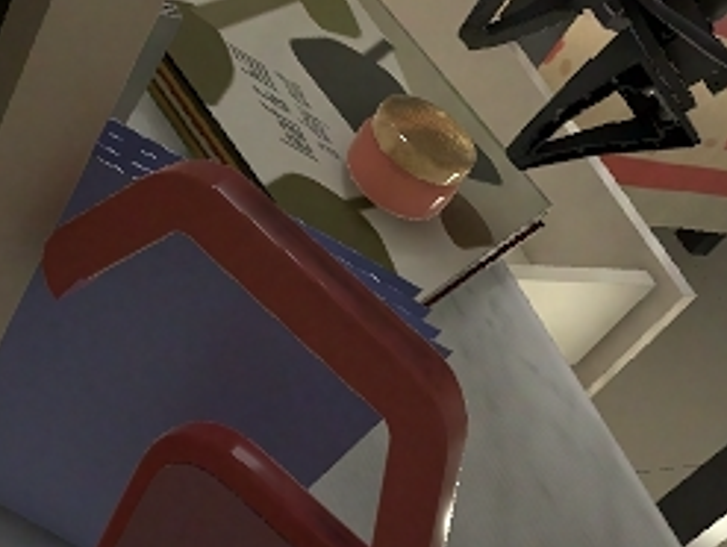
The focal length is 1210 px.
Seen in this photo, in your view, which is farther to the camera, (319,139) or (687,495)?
(687,495)

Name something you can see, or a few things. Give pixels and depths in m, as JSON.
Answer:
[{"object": "pink jar", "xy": [378, 186], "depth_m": 0.596}]

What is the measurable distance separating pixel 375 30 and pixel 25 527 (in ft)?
1.386

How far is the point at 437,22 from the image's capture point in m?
1.082

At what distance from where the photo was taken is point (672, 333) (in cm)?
224.9

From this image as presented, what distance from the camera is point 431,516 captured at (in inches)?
9.66

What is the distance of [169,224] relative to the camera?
0.254 metres

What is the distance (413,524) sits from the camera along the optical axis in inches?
9.74

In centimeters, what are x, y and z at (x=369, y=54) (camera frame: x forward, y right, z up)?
(71.2, 0.3, 12.7)

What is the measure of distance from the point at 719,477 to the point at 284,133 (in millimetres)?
486

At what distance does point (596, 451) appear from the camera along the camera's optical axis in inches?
24.01

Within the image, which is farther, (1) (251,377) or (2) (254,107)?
(2) (254,107)

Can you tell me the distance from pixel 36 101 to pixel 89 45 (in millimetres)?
17

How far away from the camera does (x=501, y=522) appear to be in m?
0.536

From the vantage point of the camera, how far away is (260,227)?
24.5cm

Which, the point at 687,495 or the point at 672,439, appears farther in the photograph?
the point at 672,439

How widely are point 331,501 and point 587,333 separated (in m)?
0.463

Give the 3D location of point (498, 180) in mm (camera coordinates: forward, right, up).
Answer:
(689, 76, 52)
